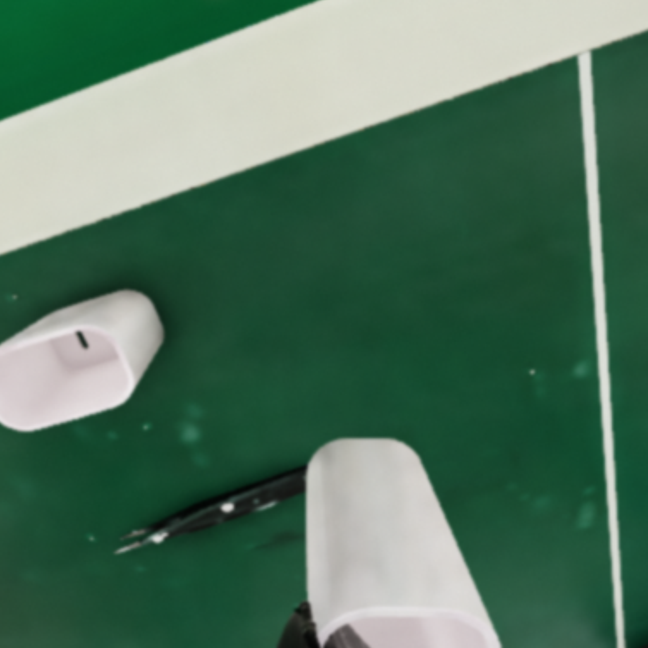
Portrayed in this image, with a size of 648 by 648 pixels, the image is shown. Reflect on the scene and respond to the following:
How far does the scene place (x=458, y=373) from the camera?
0.188 m

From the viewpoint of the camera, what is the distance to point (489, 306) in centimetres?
18.0

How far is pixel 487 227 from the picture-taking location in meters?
0.169

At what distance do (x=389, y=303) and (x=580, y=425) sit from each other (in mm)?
106

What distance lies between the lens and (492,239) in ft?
0.560

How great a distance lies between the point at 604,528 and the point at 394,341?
0.150 metres

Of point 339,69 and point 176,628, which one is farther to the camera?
point 176,628

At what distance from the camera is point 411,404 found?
0.191m

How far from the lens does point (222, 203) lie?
15.4cm

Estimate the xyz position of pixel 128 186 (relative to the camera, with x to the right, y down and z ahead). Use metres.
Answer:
(-0.069, -0.048, 0.147)

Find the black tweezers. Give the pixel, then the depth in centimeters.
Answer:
(203,509), 18.9 centimeters

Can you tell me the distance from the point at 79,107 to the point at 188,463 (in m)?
0.145

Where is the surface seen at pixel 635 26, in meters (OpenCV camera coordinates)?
(0.098, -0.095, 0.152)

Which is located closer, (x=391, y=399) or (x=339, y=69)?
(x=339, y=69)

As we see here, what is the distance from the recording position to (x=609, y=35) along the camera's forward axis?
6.00 inches

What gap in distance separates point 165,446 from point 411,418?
0.356ft

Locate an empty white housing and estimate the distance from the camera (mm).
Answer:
[16, 373], 138 mm

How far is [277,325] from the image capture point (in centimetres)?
17.2

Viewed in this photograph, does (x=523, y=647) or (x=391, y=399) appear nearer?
(x=391, y=399)
